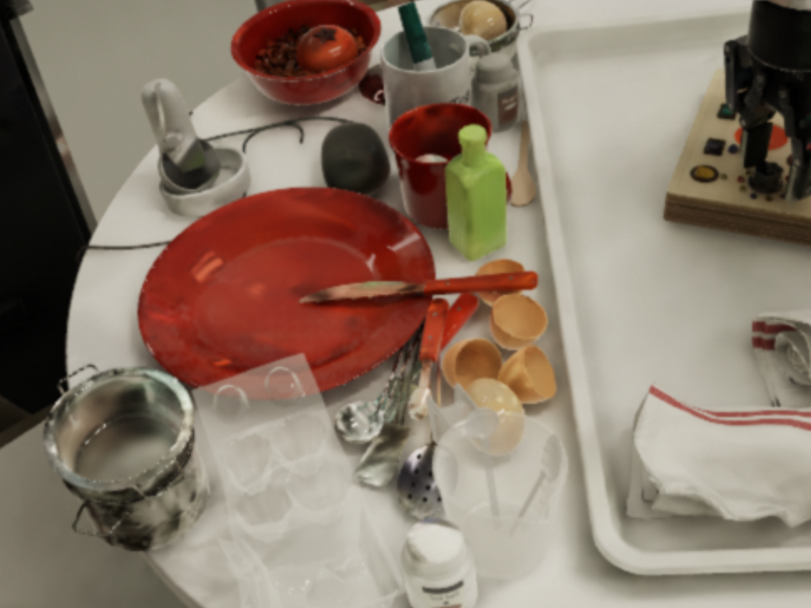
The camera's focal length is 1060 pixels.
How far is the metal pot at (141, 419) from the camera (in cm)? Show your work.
True size ≈ 10.4 cm
Edges: (43, 429), (188, 438)
Size in the image = √((188 − 43)² + (438 − 429)²) = 145 px
Distance from the camera = focal length × true size / size in the image = 1060 × 10.4 / 145 = 76.0 cm
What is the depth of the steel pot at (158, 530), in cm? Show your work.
True size ≈ 10.7 cm
Edges: (72, 529), (207, 475)
Size in the image = √((207 − 72)² + (529 − 475)²) = 145 px
Distance from the camera = focal length × true size / size in the image = 1060 × 10.7 / 145 = 78.2 cm
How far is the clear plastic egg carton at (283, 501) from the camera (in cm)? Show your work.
True size ≈ 9.4 cm
Edges: (227, 521), (356, 476)
Size in the image = √((356 − 227)² + (521 − 476)²) = 137 px
Distance from the camera = focal length × true size / size in the image = 1060 × 9.4 / 137 = 72.7 cm
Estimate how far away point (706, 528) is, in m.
0.711
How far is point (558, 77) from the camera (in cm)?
108.9
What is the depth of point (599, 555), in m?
0.715
